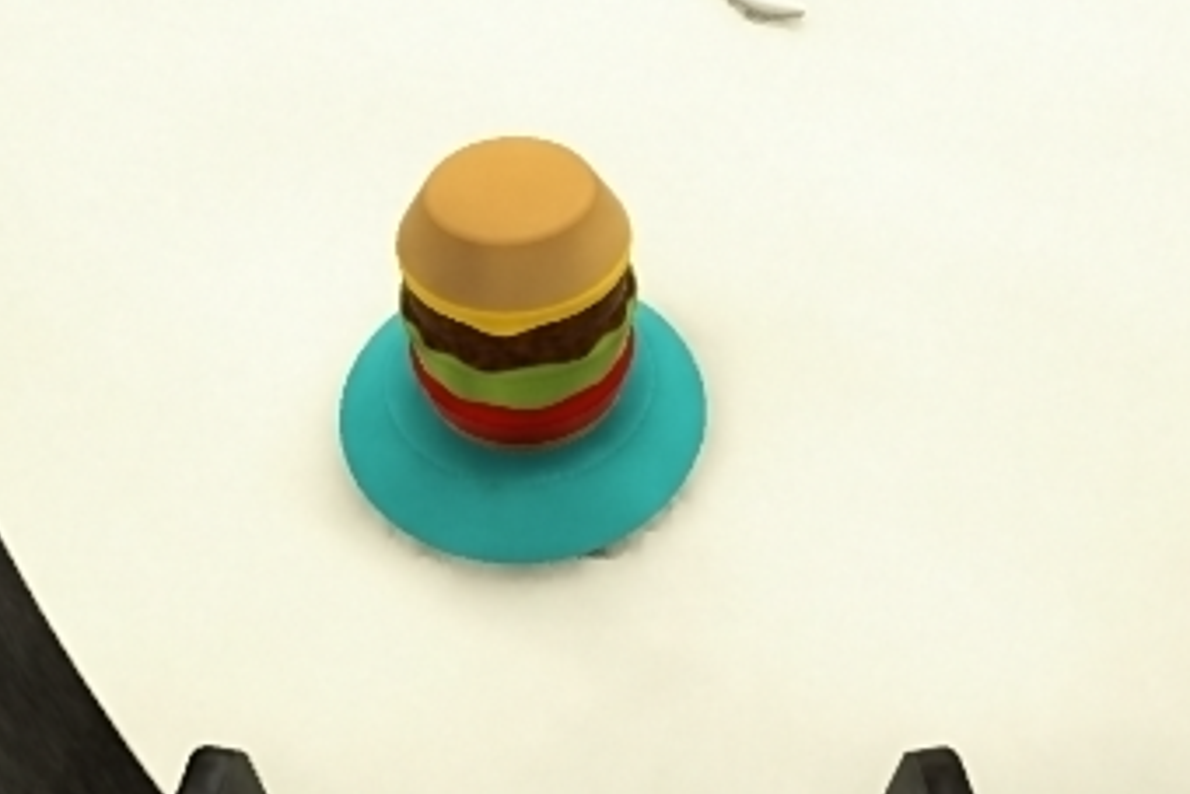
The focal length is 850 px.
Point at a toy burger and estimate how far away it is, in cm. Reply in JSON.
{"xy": [540, 267], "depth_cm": 15.7}
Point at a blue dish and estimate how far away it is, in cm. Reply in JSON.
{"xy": [411, 491], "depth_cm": 19.2}
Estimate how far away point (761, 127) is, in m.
0.309
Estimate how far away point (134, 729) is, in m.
0.155
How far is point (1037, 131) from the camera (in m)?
0.312
